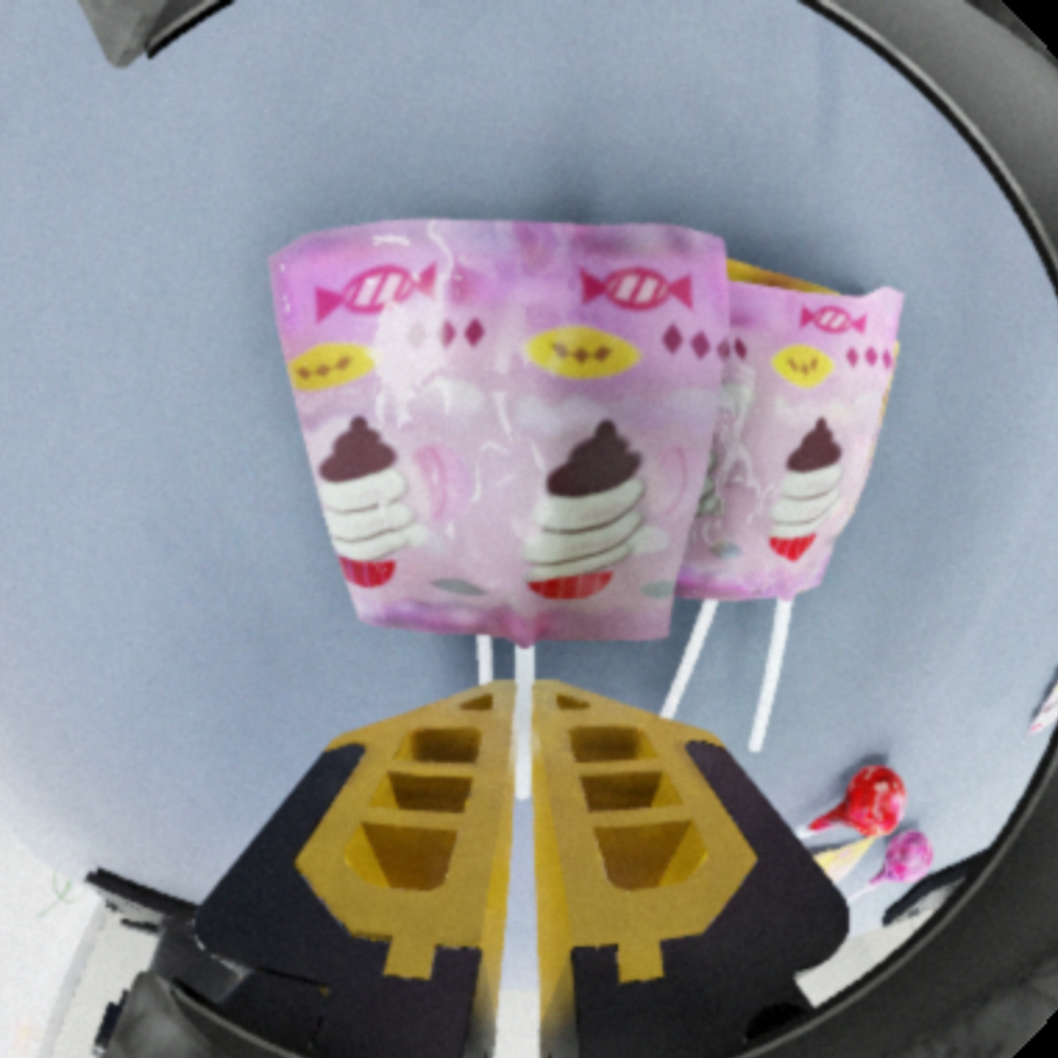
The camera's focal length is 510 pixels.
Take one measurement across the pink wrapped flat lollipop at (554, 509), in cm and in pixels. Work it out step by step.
Real size ~ 5.2 cm
Edge pixels: (323, 509), (696, 509)
Size in pixels = 696 - 323 = 373 px
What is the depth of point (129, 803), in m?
0.181
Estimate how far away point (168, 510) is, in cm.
10.7
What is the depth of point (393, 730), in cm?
7.1
